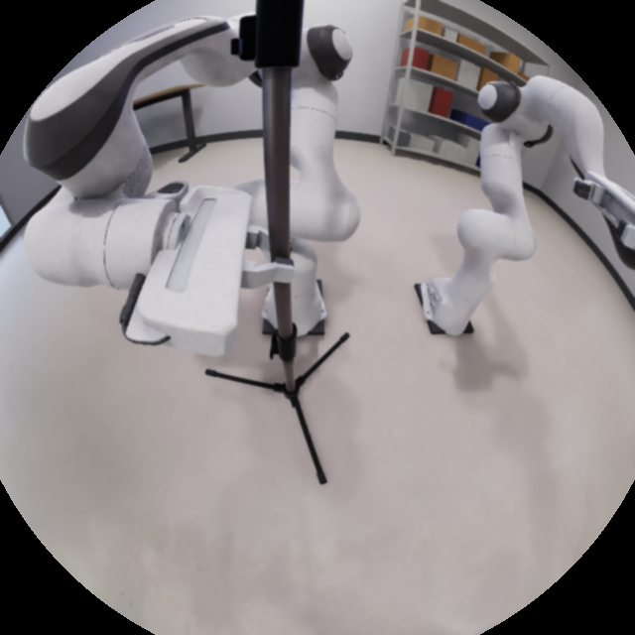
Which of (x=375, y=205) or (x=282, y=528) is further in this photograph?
(x=375, y=205)

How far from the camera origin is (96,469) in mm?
368

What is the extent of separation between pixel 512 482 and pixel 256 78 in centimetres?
112.9

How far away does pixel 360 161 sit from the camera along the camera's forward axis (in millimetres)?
1683

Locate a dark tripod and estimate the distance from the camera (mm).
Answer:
(277,59), 83 mm

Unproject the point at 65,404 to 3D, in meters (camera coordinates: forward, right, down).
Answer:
(0.447, -0.797, 0.275)

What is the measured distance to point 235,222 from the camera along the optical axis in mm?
213

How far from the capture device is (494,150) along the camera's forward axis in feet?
1.21

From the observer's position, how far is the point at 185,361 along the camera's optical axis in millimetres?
596

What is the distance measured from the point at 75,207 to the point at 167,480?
566 mm

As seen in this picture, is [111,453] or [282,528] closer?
[282,528]

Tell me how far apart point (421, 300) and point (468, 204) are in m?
1.23

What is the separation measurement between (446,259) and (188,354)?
1.04 meters

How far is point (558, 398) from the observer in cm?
55.6

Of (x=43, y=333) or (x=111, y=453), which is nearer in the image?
(x=111, y=453)

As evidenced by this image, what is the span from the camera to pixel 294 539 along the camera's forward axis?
36.3cm

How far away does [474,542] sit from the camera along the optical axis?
328mm

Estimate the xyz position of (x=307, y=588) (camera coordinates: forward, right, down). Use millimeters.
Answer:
(285, -22, 568)
